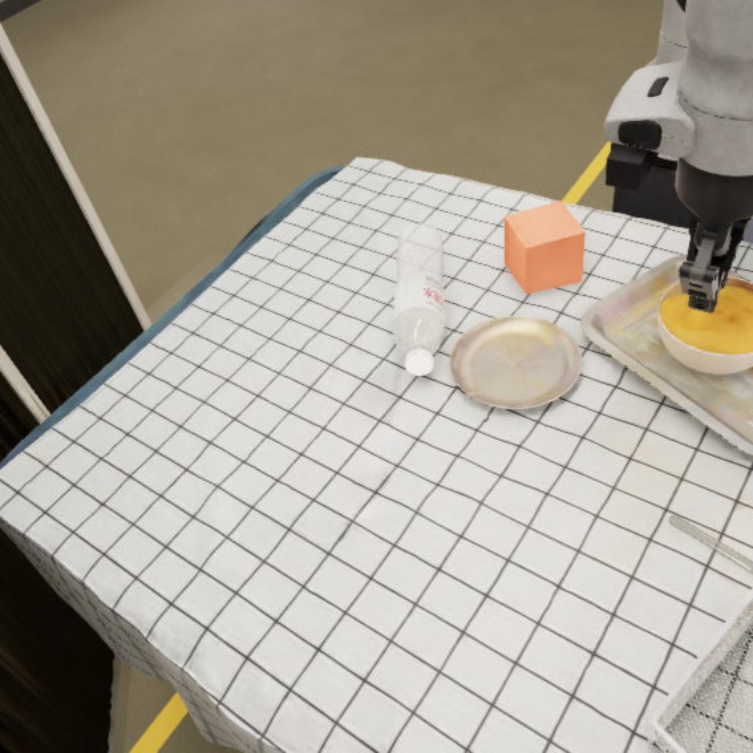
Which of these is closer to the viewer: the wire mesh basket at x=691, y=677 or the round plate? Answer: wire mesh basket
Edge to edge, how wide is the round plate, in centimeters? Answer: 13.5
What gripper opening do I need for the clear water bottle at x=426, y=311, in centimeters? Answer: 5.3
